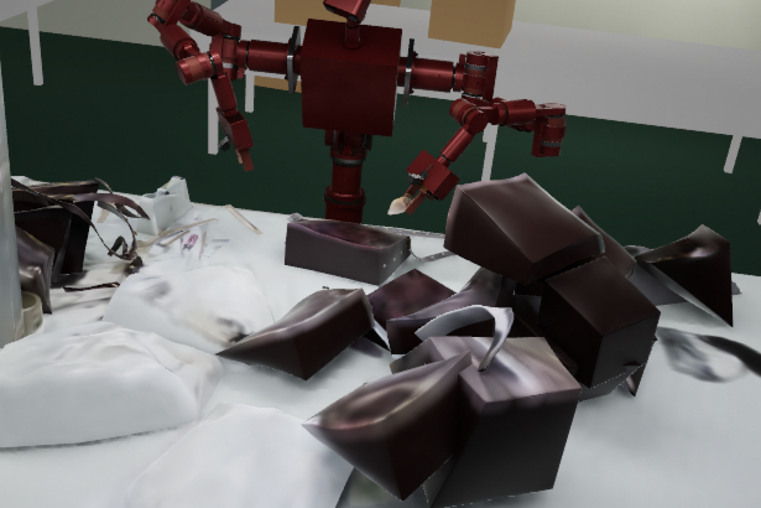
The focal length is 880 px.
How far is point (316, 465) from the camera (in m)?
1.55
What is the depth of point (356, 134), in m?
2.86
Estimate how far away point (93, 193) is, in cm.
220.6
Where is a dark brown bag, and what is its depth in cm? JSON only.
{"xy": [321, 335], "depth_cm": 187.4}
